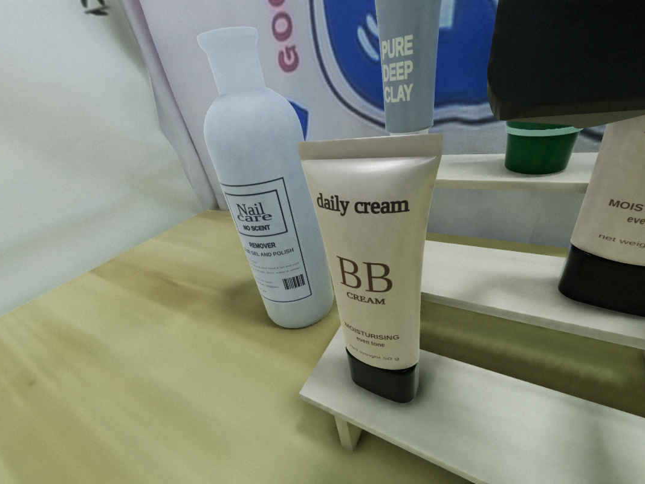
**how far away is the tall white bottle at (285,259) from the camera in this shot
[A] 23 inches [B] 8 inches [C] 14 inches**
B

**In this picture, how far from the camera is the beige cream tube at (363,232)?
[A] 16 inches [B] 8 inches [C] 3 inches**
C

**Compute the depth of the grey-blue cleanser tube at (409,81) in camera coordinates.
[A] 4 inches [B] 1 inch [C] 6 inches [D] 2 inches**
C

